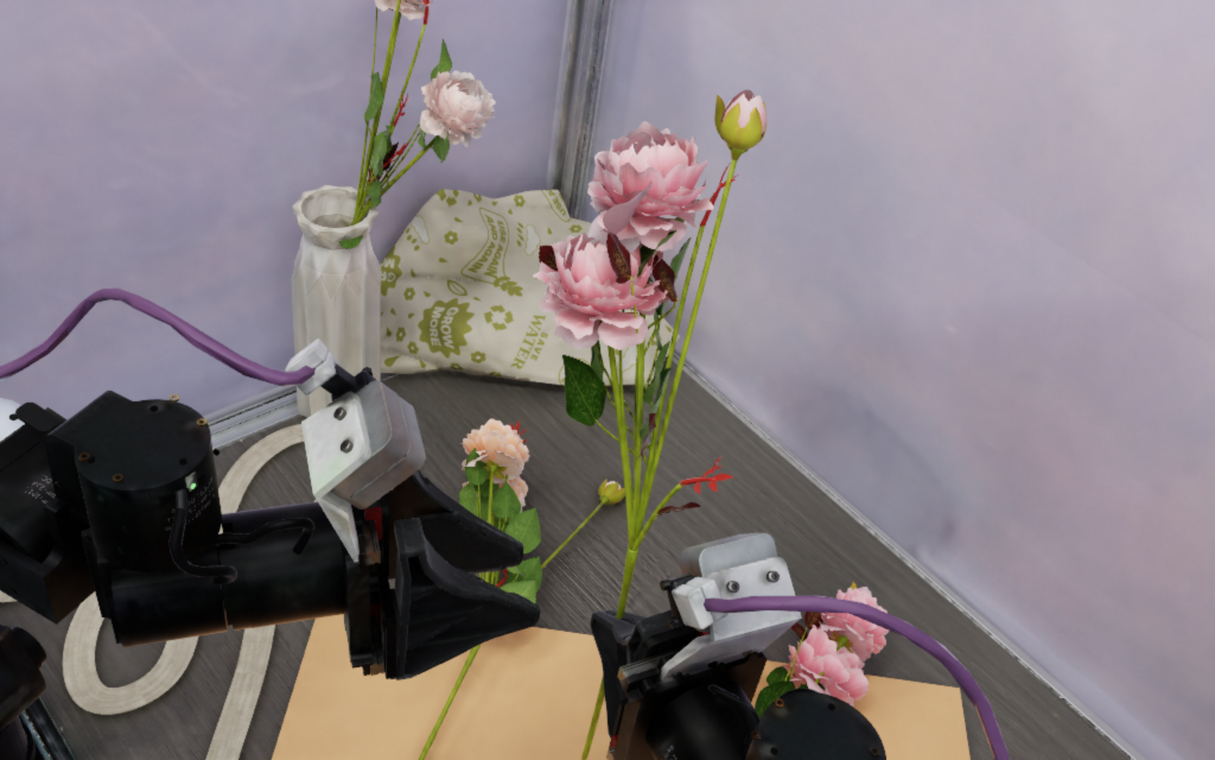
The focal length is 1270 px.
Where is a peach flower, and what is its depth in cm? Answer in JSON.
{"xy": [501, 474], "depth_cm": 113.5}
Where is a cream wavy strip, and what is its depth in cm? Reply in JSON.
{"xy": [75, 653], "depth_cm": 102.0}
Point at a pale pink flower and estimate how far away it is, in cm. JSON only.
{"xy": [446, 101], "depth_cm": 98.5}
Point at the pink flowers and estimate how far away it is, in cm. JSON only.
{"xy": [667, 173], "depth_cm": 56.9}
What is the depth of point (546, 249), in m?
0.605
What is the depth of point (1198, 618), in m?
1.020
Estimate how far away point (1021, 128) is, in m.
0.980
